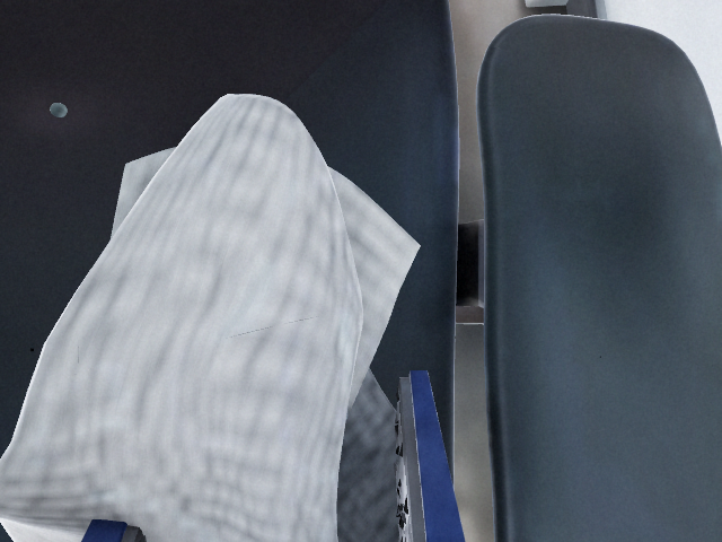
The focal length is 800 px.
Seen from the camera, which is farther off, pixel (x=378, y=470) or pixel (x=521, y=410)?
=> pixel (x=521, y=410)
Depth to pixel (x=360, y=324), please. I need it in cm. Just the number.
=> 14.0
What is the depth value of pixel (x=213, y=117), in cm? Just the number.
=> 14.7
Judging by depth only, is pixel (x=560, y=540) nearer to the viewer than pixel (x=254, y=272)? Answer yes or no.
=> No.
